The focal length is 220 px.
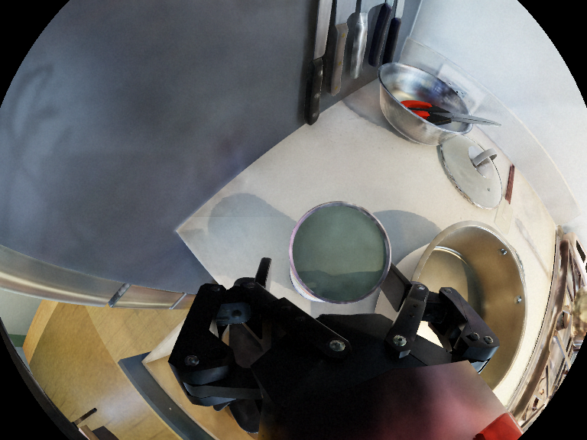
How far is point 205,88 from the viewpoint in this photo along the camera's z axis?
0.157 metres

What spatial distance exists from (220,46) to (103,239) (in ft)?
0.716

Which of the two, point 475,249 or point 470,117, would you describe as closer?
point 475,249

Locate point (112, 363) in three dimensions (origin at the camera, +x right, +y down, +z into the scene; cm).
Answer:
(-121.3, 96.6, 85.4)

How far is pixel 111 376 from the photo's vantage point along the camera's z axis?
2.672ft

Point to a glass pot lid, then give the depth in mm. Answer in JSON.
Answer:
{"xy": [471, 157], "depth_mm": 289}

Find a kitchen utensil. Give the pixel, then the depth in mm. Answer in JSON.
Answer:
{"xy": [506, 219], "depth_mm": 276}

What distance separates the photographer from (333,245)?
15.1 cm

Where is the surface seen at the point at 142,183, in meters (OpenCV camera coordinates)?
(-0.147, -0.035, 0.173)

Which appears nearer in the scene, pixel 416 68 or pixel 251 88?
pixel 251 88

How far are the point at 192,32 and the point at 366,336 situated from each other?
0.708 feet

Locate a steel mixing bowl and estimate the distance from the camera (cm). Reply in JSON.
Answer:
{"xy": [394, 89], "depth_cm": 35.9}

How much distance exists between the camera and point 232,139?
237 mm

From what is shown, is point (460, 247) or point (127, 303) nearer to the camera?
point (460, 247)

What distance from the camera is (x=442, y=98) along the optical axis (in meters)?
0.326

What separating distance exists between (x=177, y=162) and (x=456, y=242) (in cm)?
35.3

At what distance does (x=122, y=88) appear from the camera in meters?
0.098

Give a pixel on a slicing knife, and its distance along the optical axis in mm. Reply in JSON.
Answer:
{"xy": [321, 21], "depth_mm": 157}

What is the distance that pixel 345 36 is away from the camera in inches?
7.53

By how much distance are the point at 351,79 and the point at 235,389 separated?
435 millimetres

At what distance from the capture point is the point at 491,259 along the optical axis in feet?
0.676

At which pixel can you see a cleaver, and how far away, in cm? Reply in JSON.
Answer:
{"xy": [363, 24], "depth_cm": 19.3}
